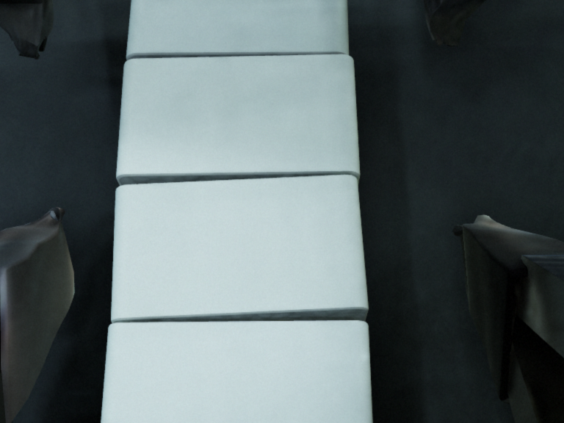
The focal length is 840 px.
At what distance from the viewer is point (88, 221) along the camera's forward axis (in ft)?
0.55

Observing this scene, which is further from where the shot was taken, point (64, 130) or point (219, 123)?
point (64, 130)

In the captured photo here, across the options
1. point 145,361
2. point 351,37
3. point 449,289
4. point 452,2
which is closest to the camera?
point 145,361

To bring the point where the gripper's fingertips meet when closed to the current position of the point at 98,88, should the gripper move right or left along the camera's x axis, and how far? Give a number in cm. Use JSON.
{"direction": "left", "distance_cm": 3.5}

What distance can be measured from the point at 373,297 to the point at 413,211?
20 mm

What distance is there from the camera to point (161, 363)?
4.61 inches

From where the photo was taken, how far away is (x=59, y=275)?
0.454 ft

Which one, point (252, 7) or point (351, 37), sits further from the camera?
point (351, 37)

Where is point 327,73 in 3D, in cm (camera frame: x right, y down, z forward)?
(0.7, -2.2, 13.5)

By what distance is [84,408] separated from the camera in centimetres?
15.3

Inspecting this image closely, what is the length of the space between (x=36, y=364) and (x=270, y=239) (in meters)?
0.04

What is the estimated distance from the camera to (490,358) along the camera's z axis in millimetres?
129

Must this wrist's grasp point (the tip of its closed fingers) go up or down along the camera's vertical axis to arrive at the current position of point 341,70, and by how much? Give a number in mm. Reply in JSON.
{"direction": "up", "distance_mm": 27}

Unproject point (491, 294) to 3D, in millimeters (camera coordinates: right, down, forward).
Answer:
(31, 12, 123)

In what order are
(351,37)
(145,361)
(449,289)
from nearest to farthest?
(145,361)
(449,289)
(351,37)

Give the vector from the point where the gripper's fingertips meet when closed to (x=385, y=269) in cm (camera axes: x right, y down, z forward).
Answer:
(2.3, 0.6, 1.4)

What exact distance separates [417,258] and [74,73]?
0.269 ft

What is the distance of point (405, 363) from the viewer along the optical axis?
15.5 cm

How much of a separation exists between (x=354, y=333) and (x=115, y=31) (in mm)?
98

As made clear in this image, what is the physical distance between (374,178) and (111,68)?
0.199ft

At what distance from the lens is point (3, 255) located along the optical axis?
4.80 inches

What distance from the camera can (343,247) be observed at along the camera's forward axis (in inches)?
4.86

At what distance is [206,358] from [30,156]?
2.99 inches

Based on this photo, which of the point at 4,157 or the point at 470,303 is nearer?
the point at 470,303

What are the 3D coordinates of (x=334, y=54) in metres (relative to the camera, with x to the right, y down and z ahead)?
(0.008, -0.025, 0.136)

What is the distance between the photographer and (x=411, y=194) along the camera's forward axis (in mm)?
168

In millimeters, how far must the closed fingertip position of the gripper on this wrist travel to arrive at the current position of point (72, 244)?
41
